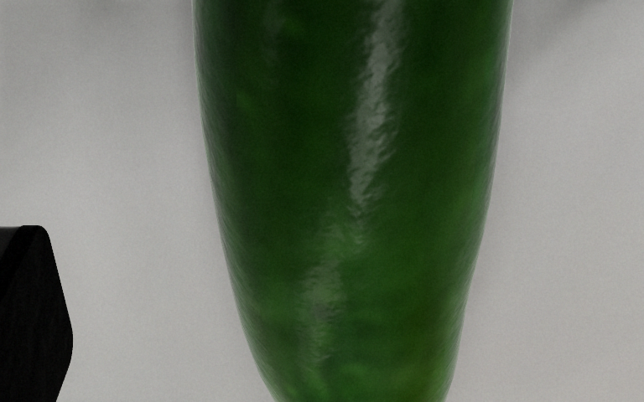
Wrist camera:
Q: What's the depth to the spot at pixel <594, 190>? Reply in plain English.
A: The spot at pixel <594, 190> lies at roughly 15.9 centimetres from the camera.
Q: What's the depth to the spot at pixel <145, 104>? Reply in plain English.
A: The spot at pixel <145, 104> lies at roughly 14.8 centimetres from the camera.
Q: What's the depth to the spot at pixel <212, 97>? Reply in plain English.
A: The spot at pixel <212, 97> lies at roughly 11.4 centimetres from the camera.
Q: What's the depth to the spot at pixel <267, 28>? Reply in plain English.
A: The spot at pixel <267, 28> lies at roughly 10.0 centimetres from the camera.
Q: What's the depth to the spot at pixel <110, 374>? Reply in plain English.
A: The spot at pixel <110, 374> lies at roughly 19.0 centimetres from the camera.
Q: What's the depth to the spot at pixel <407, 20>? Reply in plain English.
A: The spot at pixel <407, 20> lies at roughly 9.6 centimetres from the camera.
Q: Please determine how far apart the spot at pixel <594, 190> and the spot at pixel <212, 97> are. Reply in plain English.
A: A straight line from the spot at pixel <594, 190> to the spot at pixel <212, 97> would be 8.6 centimetres long.
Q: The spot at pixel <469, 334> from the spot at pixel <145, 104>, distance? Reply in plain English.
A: A string stretched from the spot at pixel <469, 334> to the spot at pixel <145, 104> would measure 9.2 centimetres.
